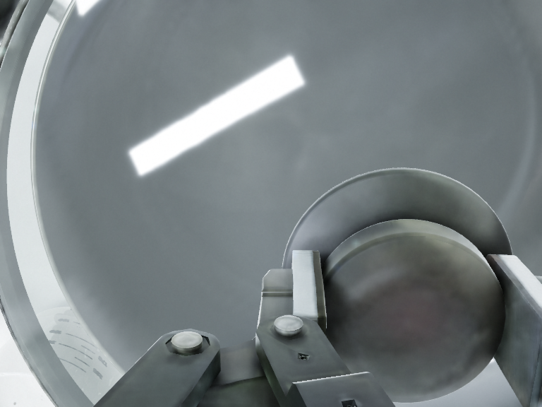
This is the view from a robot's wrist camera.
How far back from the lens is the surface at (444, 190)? around 16.0 cm
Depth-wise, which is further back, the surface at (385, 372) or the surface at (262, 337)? the surface at (385, 372)
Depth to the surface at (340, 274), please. around 14.5 cm
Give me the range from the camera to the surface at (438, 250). around 14.1 cm
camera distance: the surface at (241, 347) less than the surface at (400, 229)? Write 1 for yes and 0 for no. 1
